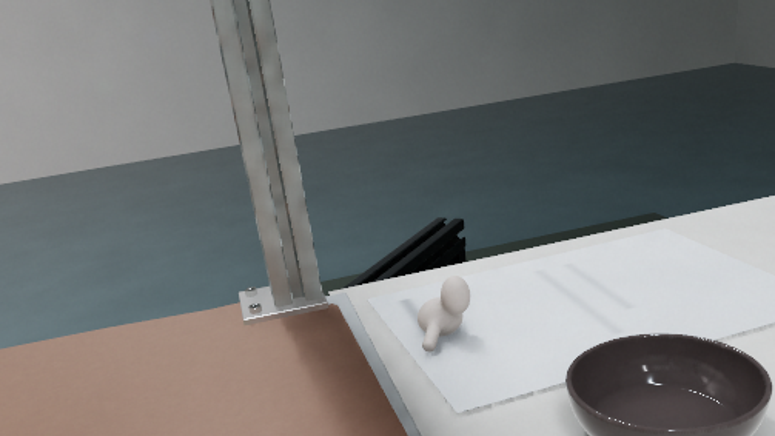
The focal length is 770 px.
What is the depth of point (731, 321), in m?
0.556
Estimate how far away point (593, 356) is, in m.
0.473
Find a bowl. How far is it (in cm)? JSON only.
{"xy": [670, 402], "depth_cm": 46.3}
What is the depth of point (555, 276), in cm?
66.6
